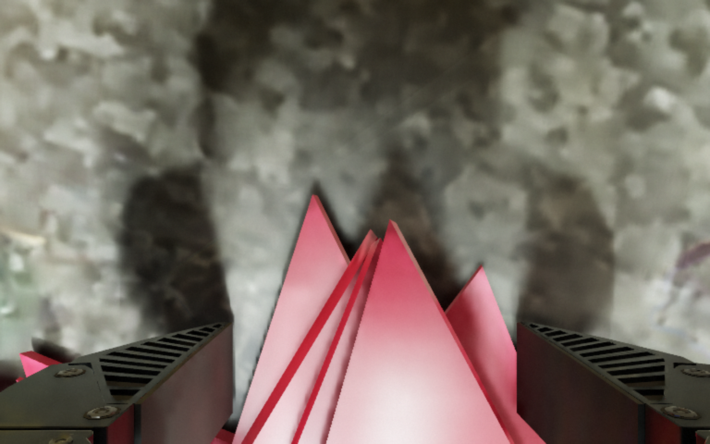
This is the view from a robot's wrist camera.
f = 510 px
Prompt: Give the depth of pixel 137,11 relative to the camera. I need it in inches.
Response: The camera is 5.6in from pixel 137,11.

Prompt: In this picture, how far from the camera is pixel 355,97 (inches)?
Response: 5.7in from the camera.

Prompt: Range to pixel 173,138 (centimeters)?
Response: About 14.6cm.

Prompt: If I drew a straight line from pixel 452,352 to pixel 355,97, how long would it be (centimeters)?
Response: Estimated: 7.5cm.

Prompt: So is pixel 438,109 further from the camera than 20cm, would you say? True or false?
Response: false

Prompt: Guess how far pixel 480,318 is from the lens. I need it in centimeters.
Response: That's 15.1cm.

